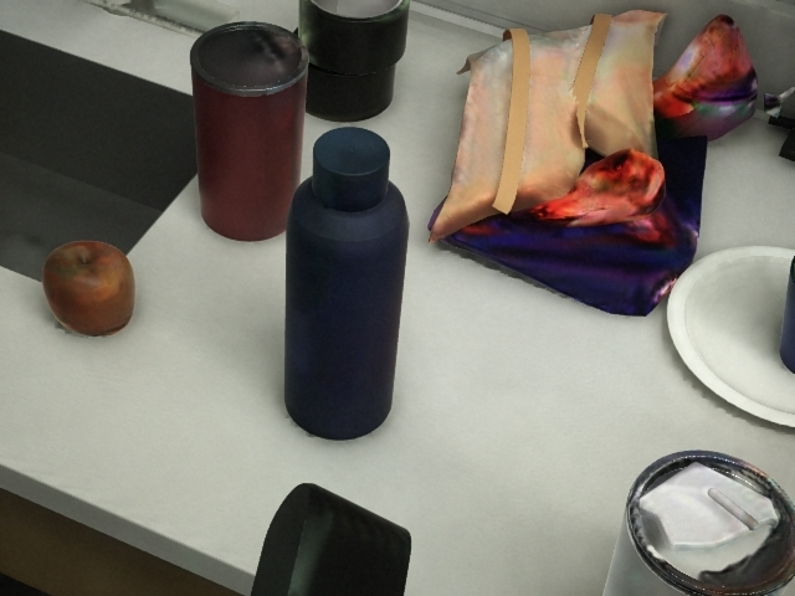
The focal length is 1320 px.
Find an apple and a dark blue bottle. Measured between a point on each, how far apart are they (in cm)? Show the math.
Apple: pixel (85, 277), depth ≈ 89.3 cm
Dark blue bottle: pixel (362, 330), depth ≈ 80.3 cm
Offset across the image ≈ 19.2 cm
Depth offset = 89.3 - 80.3 = 9.0 cm
Straight-line distance = √(offset across the image² + depth offset²) = √(19.2² + 9.0²) = 21.2 cm
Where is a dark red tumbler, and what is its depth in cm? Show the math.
Position in the image: (234, 145)
Edges: (249, 21), (249, 242)
Span in the image = 242 - 21 = 221 px
Real span ≈ 16.4 cm
Depth = focal length × real span / span in the image = 1320 × 16.4 / 221 = 98.0 cm
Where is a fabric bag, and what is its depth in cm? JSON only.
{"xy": [507, 158], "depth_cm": 101.8}
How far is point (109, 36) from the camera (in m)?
1.178
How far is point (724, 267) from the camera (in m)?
1.008
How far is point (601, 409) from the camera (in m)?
0.915
